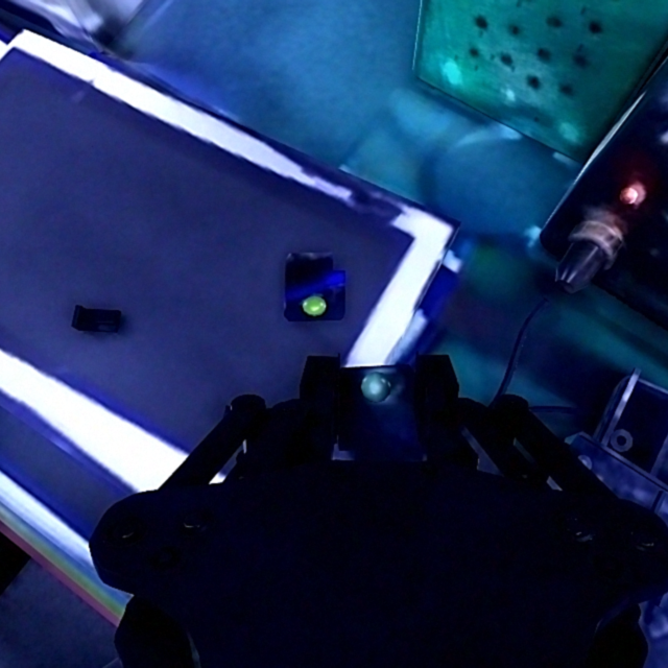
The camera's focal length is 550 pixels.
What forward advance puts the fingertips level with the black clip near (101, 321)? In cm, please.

I'd say 6.8 cm.

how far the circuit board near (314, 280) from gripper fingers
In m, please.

Approximately 0.088 m.

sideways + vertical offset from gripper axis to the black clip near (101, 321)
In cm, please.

Move 11.0 cm to the left and 1.5 cm down.

